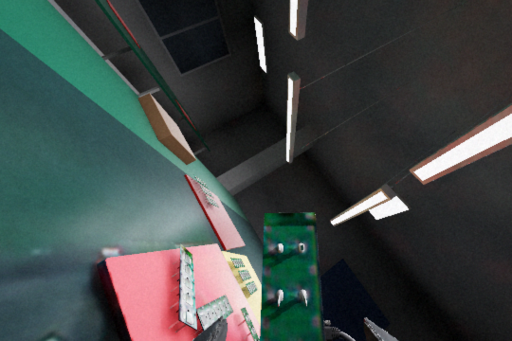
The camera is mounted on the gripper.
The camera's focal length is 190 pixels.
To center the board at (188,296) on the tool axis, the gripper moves 16.0 cm to the left and 14.7 cm down.
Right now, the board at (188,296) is 28.2 cm from the gripper tips.
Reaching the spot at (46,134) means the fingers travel 36.2 cm to the left, 11.0 cm up and 19.7 cm forward.
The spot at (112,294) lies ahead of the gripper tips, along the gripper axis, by 11.2 cm.
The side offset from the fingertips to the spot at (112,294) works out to 21.1 cm to the left.
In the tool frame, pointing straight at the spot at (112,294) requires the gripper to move down.
